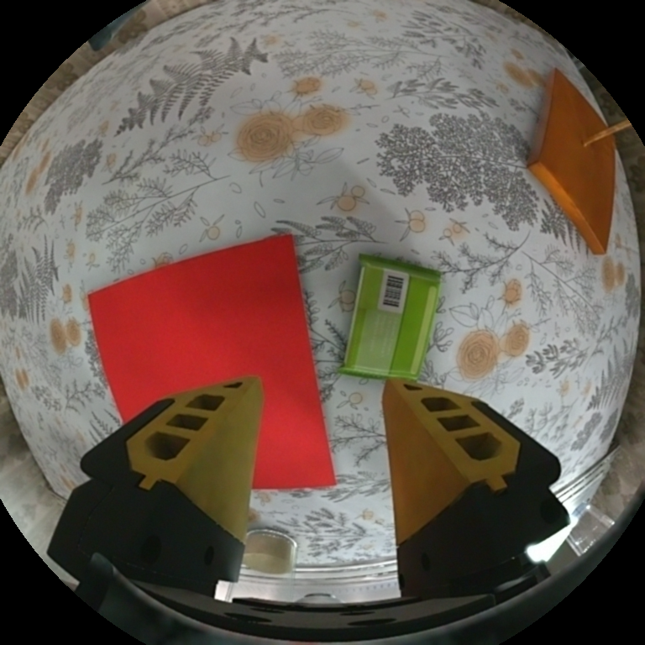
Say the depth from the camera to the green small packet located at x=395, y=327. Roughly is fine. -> About 6 inches from the camera.
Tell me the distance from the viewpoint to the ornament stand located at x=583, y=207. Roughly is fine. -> Looks like 5 inches.
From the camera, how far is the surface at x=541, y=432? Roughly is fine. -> Maybe 7 inches.
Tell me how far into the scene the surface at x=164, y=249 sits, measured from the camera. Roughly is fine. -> About 6 inches from the camera.
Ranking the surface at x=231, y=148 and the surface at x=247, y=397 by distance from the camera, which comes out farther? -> The surface at x=231, y=148 is further away.
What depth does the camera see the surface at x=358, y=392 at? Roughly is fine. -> 7 inches from the camera.
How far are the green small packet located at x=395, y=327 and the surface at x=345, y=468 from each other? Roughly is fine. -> roughly 5 inches
